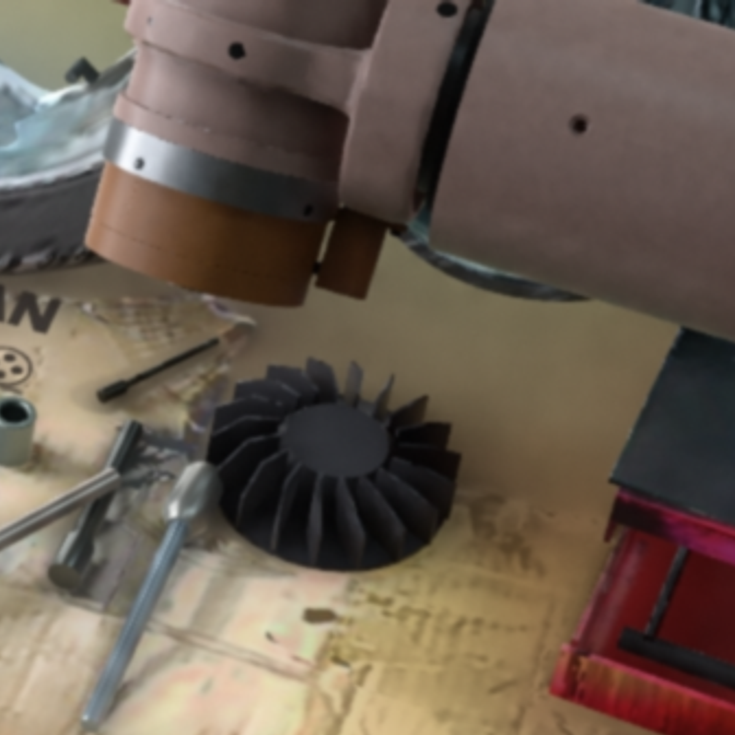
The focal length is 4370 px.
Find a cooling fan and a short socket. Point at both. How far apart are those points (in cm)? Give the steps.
Cooling fan: at (300, 469), depth ~ 215.3 cm
Short socket: at (7, 423), depth ~ 216.0 cm
Difference across the image ~ 14.7 cm
Depth difference = 216.0 - 215.3 = 0.7 cm
Distance = sqrt(difference across the image**2 + depth difference**2) = sqrt(14.7**2 + 0.7**2) = 14.7 cm
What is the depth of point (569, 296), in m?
2.060
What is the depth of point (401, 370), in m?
2.263
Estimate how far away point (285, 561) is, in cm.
215.5
